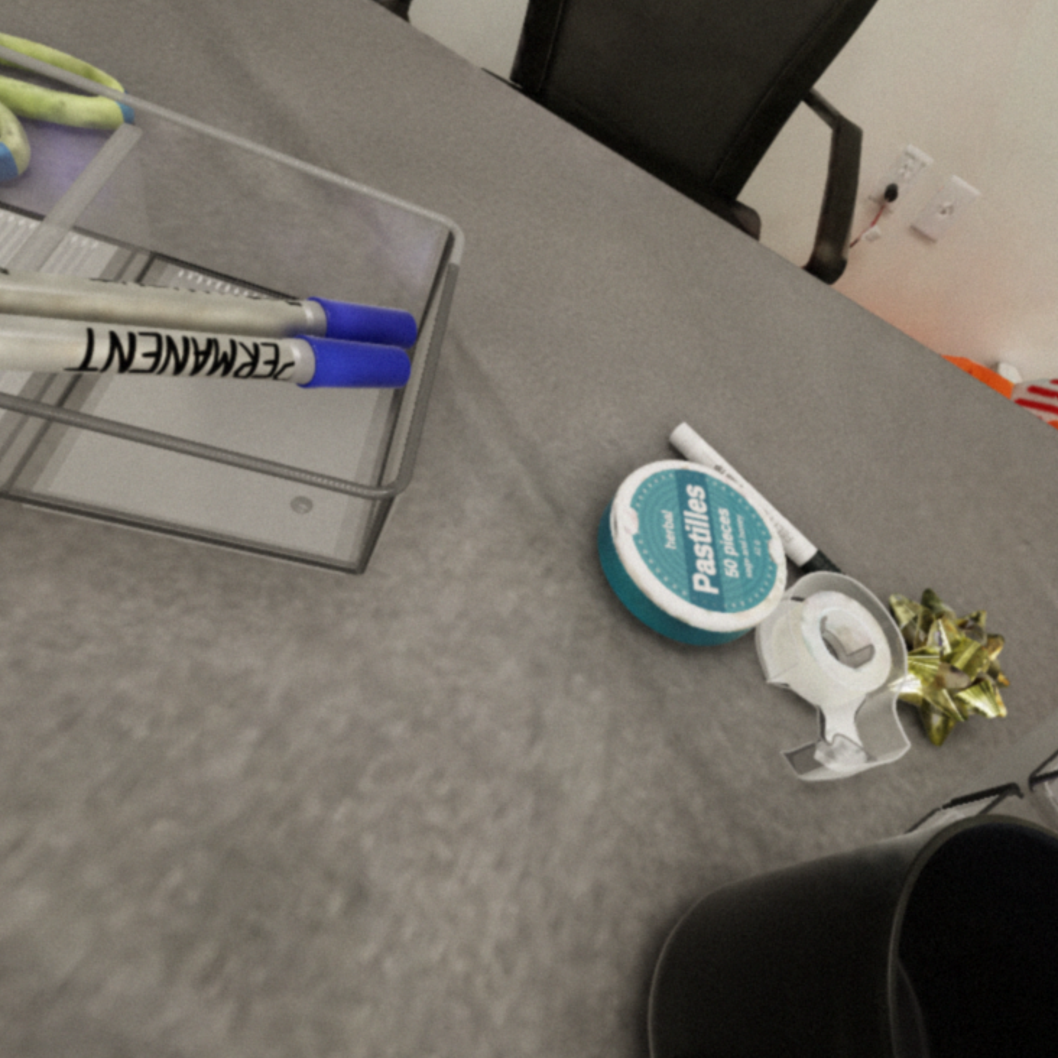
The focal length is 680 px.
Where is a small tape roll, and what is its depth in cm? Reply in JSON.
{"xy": [830, 600], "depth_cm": 27.5}
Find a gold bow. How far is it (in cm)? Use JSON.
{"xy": [935, 659], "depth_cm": 27.3}
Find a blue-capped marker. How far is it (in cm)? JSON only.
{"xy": [153, 349], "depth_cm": 18.4}
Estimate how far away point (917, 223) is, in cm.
146.0
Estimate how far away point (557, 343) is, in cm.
32.3
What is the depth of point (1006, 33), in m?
1.201
